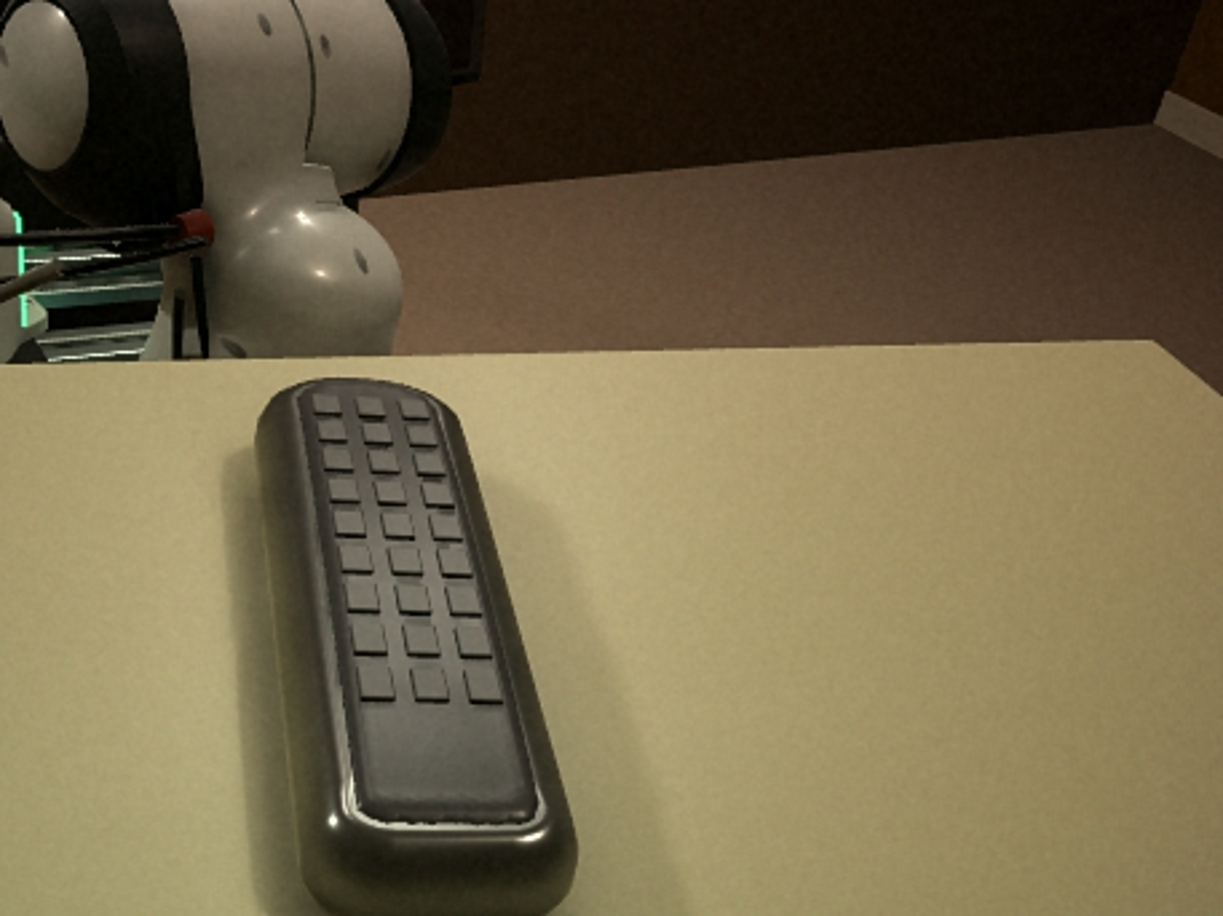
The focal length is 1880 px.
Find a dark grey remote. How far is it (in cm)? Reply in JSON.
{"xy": [416, 657], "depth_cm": 32.1}
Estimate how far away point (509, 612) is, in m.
0.344
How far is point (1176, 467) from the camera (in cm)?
46.8
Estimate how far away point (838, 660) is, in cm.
37.8
